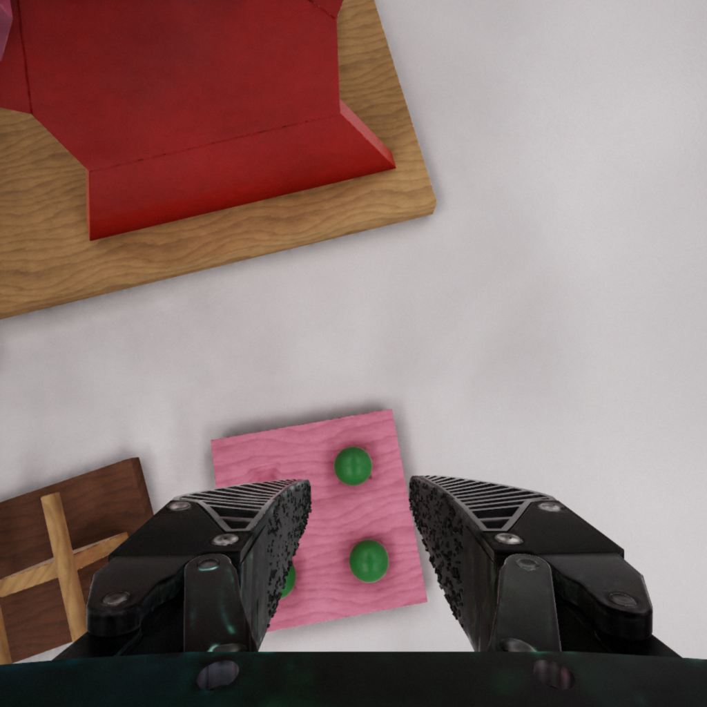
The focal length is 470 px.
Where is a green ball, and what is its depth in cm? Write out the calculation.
Pixel: (358, 467)
Edges: (339, 452), (366, 479)
Size in the image = √((366 - 339)² + (479 - 452)²) = 38 px
Real size ≈ 1.7 cm
Depth = focal length · real size / size in the image = 470 · 1.7 / 38 = 21.0 cm
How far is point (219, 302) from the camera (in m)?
0.247
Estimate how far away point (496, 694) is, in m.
0.032
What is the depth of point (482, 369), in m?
0.242
